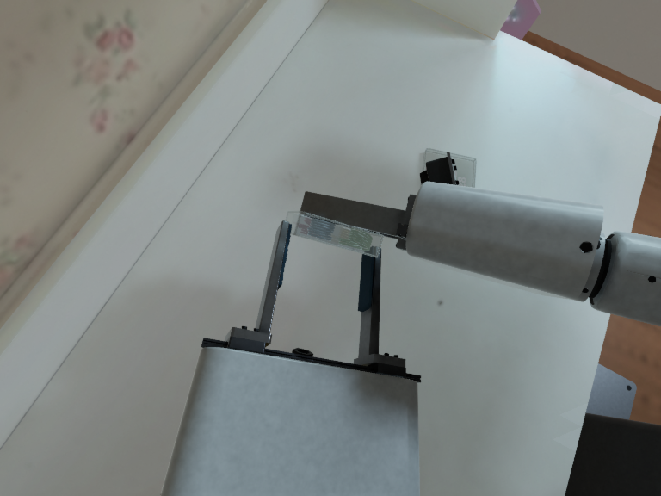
Q: Need the farther of the spot at pixel (603, 430) and the spot at pixel (328, 461) from the camera.
A: the spot at pixel (603, 430)
Q: depth of the small clear plastic box at (358, 239)
No need to be exact.
A: approx. 12 in
Q: The spot at pixel (619, 280) is how far from the camera? No need to be exact.
A: approx. 8 in
Q: Is the spot at pixel (468, 211) nearer than 12 in to the camera or not? True or false?
A: true
Q: In three-dimensional space, how far apart are the small clear plastic box at (358, 239) and the spot at pixel (507, 229)? No need to be exact.
A: approx. 5 in
Q: What's the spatial distance between the spot at pixel (468, 211) and the spot at pixel (603, 430)? No need to be exact.
A: approx. 20 in
